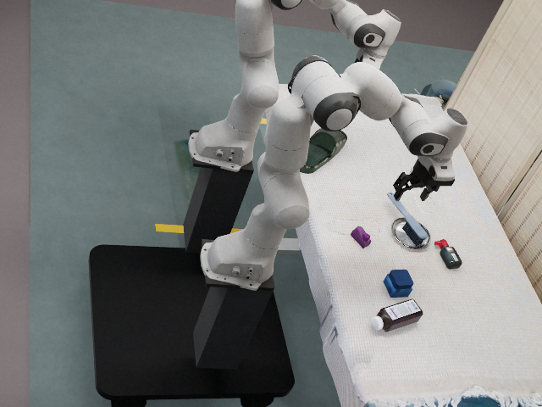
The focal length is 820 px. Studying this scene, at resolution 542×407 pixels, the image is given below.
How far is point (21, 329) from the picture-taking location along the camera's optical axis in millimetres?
2934

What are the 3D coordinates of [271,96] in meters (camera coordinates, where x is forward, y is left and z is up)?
(2.480, -0.001, 0.324)

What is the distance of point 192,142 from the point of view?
2.760 m

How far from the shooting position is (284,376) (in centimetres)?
292.0

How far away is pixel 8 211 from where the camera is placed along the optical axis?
129.61 inches

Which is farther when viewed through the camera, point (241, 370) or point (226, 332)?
point (241, 370)

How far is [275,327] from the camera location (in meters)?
3.065

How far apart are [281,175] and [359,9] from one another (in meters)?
0.751

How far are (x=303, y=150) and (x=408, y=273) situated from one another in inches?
27.03

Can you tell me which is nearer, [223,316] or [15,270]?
[223,316]

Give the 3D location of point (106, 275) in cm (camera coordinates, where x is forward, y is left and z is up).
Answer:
(300.9, 60.5, -26.3)

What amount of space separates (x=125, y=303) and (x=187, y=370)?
344 mm

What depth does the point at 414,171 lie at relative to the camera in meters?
2.396

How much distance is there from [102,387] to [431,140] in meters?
1.335

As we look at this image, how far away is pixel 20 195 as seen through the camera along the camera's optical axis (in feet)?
11.057

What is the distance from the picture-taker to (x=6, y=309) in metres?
2.974

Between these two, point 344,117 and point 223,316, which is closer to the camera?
point 344,117
